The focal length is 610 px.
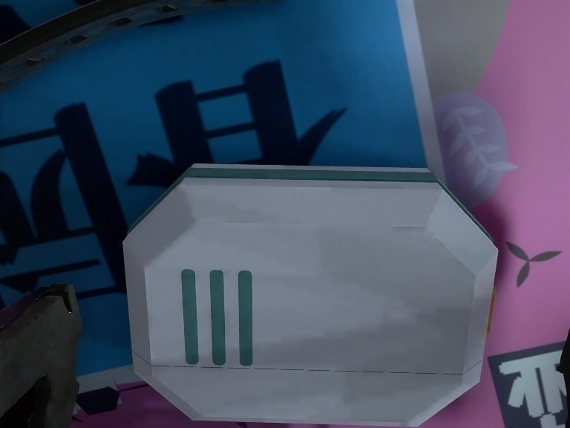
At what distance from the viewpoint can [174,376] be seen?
0.336ft

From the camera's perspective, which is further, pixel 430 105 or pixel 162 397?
pixel 162 397

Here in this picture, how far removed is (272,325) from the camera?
0.10m

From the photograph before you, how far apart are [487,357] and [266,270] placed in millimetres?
56

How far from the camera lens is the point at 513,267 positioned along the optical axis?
0.381ft

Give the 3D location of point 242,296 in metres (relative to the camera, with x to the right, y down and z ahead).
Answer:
(-0.007, 0.013, 0.097)

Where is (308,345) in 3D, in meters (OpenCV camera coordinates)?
(0.004, 0.021, 0.099)

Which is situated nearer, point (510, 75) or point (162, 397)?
point (510, 75)

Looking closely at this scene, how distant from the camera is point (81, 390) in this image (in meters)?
0.13

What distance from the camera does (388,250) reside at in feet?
0.31

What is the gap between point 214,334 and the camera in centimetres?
9.9

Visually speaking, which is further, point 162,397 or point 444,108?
point 162,397

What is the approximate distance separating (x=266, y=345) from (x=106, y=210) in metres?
0.04

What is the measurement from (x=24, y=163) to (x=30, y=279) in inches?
0.95

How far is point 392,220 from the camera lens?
0.303ft

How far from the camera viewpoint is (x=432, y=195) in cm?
9.4
